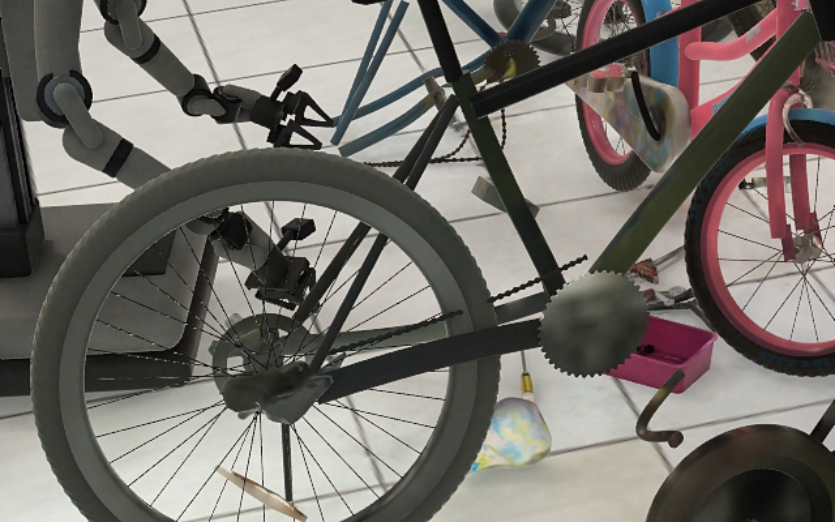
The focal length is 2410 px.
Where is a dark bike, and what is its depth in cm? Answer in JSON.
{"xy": [714, 144], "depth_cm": 355.1}
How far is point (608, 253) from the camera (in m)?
3.572
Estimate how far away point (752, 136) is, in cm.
404.4
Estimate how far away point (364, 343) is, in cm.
348.8
